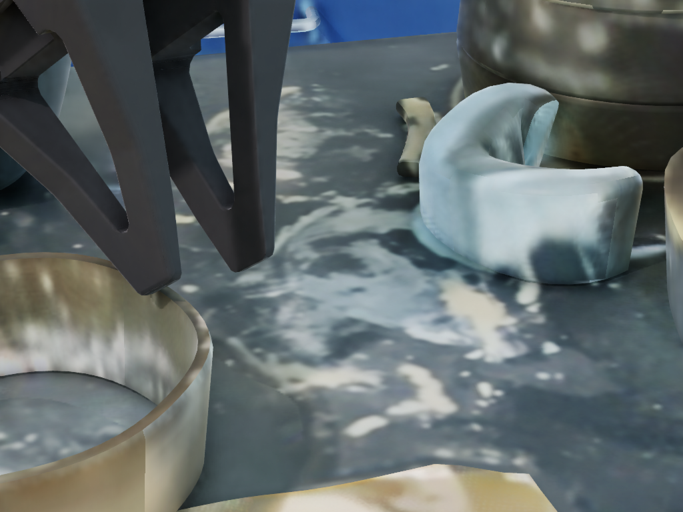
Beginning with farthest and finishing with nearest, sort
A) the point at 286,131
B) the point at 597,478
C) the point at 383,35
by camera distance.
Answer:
the point at 383,35 > the point at 286,131 > the point at 597,478

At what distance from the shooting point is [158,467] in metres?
0.338

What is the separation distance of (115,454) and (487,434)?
0.097m

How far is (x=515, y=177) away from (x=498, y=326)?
0.043 meters

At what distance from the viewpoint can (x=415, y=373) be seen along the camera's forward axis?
1.334ft

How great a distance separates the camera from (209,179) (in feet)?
1.328

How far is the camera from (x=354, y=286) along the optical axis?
0.448m

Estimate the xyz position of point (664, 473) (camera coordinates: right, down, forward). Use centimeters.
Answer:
(7.1, 4.8, 36.4)

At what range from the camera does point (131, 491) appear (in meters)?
0.333

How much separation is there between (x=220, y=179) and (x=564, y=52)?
14.1cm

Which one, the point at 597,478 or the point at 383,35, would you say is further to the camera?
the point at 383,35

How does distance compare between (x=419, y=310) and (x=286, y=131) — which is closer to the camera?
(x=419, y=310)

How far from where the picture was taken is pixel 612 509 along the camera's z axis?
1.158 ft

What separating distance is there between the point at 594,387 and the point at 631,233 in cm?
6.2

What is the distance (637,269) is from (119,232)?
0.150 m

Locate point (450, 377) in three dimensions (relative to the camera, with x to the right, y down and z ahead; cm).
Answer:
(2.7, 3.0, 40.4)

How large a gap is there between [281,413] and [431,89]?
0.212m

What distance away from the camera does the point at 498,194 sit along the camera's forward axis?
0.441m

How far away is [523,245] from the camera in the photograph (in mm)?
441

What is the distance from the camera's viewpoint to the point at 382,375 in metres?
0.406

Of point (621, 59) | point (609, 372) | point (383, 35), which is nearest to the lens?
point (609, 372)

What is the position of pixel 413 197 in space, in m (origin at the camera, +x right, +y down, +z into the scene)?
(0.022, -0.018, 0.497)

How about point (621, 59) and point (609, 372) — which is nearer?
point (609, 372)
